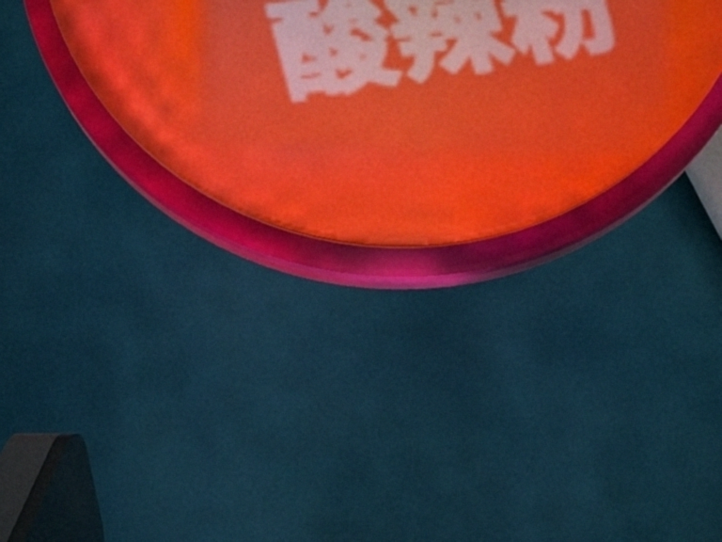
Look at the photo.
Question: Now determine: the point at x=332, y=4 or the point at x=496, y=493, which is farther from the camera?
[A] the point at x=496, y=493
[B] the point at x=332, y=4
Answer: [A] the point at x=496, y=493

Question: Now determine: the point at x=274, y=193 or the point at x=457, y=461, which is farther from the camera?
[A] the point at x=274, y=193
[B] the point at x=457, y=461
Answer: [B] the point at x=457, y=461

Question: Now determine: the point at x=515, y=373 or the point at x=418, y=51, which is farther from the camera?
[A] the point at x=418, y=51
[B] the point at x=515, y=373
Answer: [B] the point at x=515, y=373

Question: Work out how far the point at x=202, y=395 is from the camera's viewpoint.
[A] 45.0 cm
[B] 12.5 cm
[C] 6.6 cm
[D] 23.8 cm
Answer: [D] 23.8 cm

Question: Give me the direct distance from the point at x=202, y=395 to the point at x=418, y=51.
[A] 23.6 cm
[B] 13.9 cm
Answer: [B] 13.9 cm

